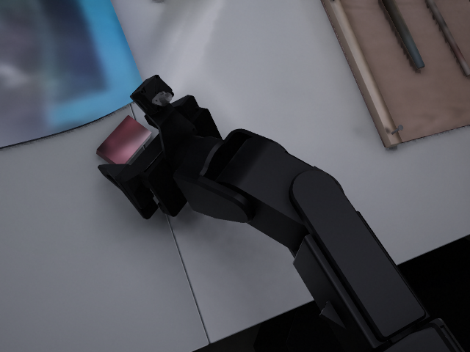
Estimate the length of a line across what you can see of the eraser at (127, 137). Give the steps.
Real span ≈ 5.9 cm
Edge pixels: (106, 161), (140, 124)
Apparent span = √((140 - 106)² + (161 - 124)²) = 50 px
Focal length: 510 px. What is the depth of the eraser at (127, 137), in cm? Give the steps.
Distance = focal length × real span / apparent span = 510 × 5.9 / 50 = 60.2 cm
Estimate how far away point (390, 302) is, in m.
0.39
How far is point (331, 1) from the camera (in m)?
0.75
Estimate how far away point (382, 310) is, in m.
0.39
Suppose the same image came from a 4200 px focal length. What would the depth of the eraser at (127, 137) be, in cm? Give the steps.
Distance = focal length × real span / apparent span = 4200 × 5.9 / 50 = 495.6 cm
